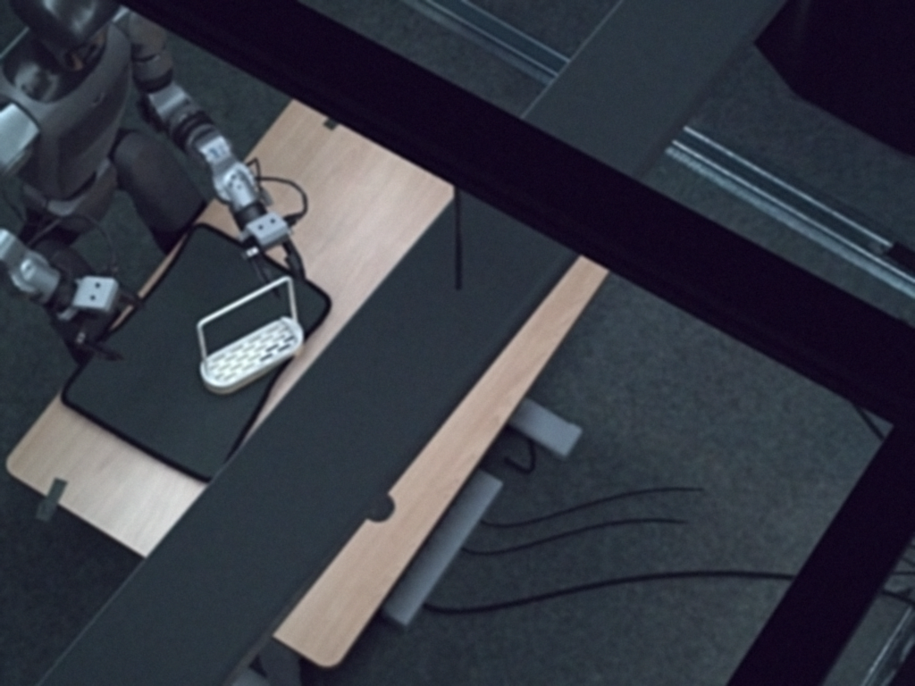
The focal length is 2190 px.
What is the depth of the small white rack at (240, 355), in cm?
331.6
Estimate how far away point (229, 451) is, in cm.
327.3
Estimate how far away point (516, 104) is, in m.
4.31
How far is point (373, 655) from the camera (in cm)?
380.4
